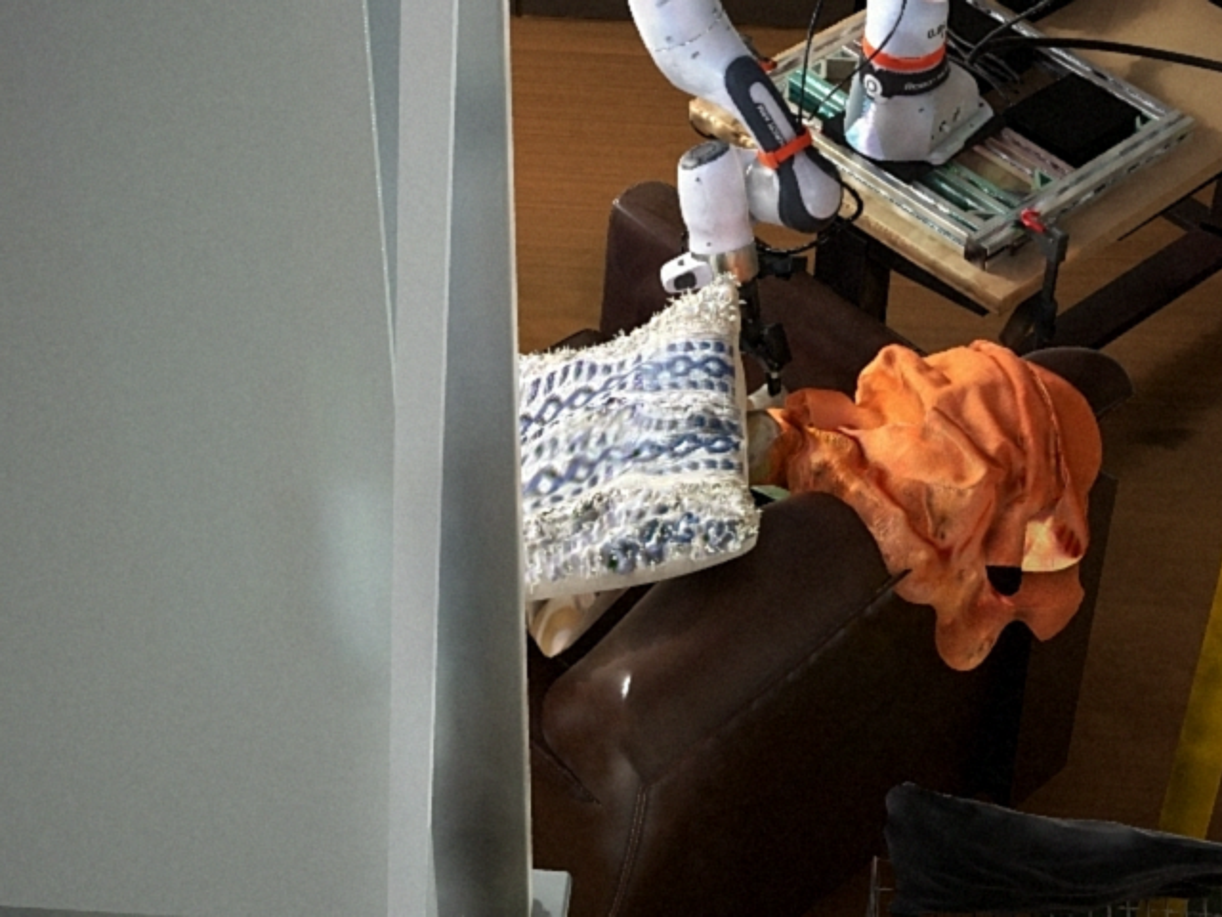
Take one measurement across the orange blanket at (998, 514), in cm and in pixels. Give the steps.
Actual size ≈ 37.5 cm
Endpoints: (857, 387), (1084, 591)
Apparent size = sqrt((1084 - 857)^2 + (591 - 387)^2) = 305 px
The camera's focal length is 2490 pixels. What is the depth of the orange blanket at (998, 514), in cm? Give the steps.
Depth = focal length * actual size / apparent size = 2490 * 37.5 / 305 = 306.1 cm
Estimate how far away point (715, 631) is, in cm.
274.9
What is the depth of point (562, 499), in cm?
286.2
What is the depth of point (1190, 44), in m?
3.812
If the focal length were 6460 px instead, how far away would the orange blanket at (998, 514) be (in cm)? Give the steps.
Depth = focal length * actual size / apparent size = 6460 * 37.5 / 305 = 794.3 cm
